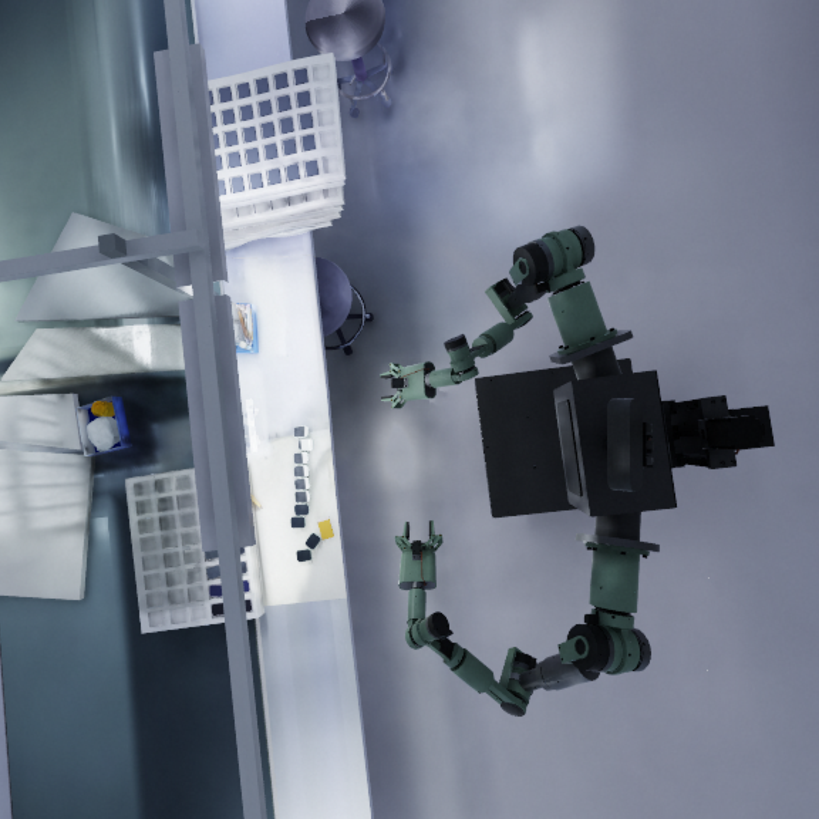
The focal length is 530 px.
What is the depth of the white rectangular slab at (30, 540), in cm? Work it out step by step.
Real span ≈ 45.8 cm
Edges: (27, 597), (37, 452)
Span in the image = √((37 - 27)² + (597 - 452)²) = 145 px
Distance from the camera = focal length × real span / span in the image = 530 × 45.8 / 145 = 167.4 cm
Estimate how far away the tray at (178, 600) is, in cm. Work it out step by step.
Real span ≈ 46.8 cm
Edges: (166, 472), (183, 628)
Span in the image = √((183 - 166)² + (628 - 472)²) = 157 px
Distance from the camera = focal length × real span / span in the image = 530 × 46.8 / 157 = 158.0 cm
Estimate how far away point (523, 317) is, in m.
1.472
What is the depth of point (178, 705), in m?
1.633
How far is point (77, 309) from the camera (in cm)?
170.7
